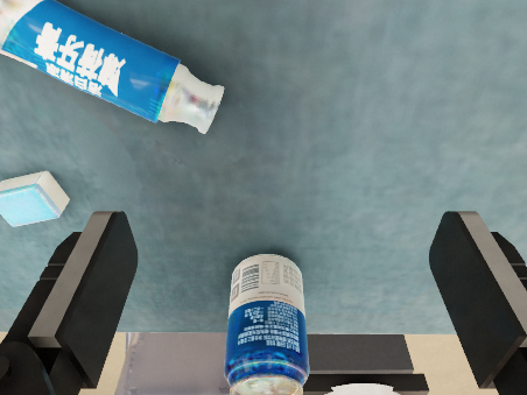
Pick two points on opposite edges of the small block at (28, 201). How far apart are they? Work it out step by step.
Actual size: about 3.6 cm
Endpoints: (23, 176), (33, 222)
Size in pixels = sqrt((33 - 23)^2 + (222 - 176)^2) = 47 px
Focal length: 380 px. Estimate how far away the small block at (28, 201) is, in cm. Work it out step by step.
Distance = focal length * actual size / size in pixels = 380 * 3.6 / 47 = 29.1 cm
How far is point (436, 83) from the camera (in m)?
0.25
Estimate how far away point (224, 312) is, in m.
0.42
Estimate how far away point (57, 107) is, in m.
0.26
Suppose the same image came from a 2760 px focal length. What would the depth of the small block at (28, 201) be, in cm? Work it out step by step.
Distance = focal length * actual size / size in pixels = 2760 * 3.6 / 47 = 211.4 cm
